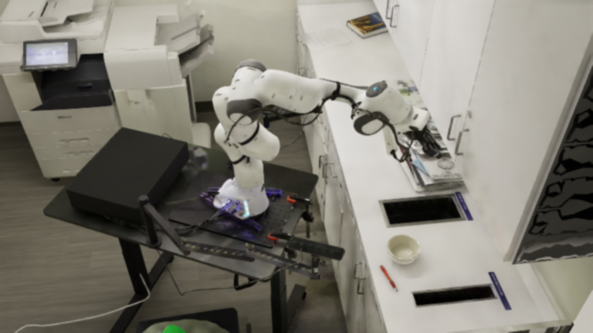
**Question:** Tell me the distance from the viewpoint to the door located at (x=407, y=11). Give it in m.
**Answer:** About 2.38 metres

**Question:** For a 0.3 metres opening, is the cream bowl narrow enough? True or false?
**Answer:** True

**Question:** please estimate depth for the cabinet door located at (x=503, y=107)
Give it in m.
**Answer:** About 1.59 metres

